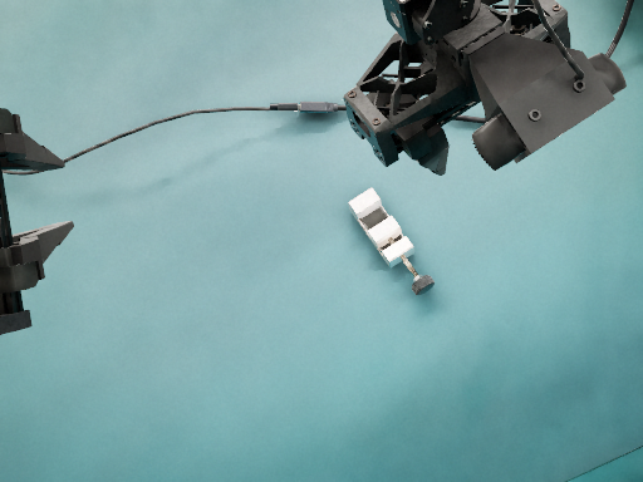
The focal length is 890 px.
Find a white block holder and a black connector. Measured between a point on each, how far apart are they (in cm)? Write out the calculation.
White block holder: at (397, 252), depth ≈ 74.7 cm
Black connector: at (319, 106), depth ≈ 80.5 cm
Gap in the image plane ≈ 14.8 cm
Depth gap = 80.5 - 74.7 = 5.8 cm
Total distance = √(gap in the image plane² + depth gap²) = √(14.8² + 5.8²) = 15.9 cm
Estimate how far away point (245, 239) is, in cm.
79.0
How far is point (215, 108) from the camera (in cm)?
80.3
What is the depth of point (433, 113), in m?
0.556
